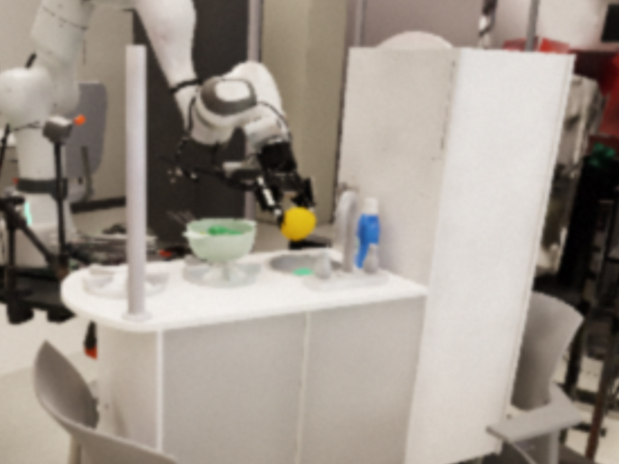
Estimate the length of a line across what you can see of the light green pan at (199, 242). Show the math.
Real span: about 11.0 cm
Edge pixels: (189, 239), (254, 239)
Apparent span = 254 - 189 = 65 px
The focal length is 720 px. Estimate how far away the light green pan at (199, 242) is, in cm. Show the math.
Distance from the camera = focal length * real span / apparent span = 720 * 11.0 / 65 = 121.8 cm
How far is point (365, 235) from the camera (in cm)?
127.2
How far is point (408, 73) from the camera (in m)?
1.199
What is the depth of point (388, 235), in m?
1.299
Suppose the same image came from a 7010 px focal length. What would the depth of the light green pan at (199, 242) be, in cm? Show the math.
Distance from the camera = focal length * real span / apparent span = 7010 * 11.0 / 65 = 1186.3 cm
